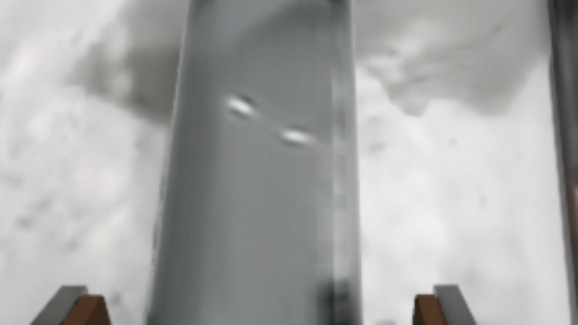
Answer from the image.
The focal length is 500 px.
Prompt: If I drew a straight line from the surface at (250, 123) to the surface at (558, 113), how long would it be, in metres? Roughly is fine.
Response: 0.07m

Prompt: Checking: how far is the grey pipe fitting at (289, 182) from my camera right now, in metres? Roughly is fine.
Response: 0.07m

Prompt: how far away is the surface at (190, 3) from the camera in this shot
(in metres) Roughly is fine.
Response: 0.09m

Prompt: How far from the camera would you say the surface at (250, 123) is, in metres? Roughly is fine.
Response: 0.07m

Prompt: If I'm looking through this camera, how far away is the surface at (303, 56), in metres? Roughly is fine.
Response: 0.08m

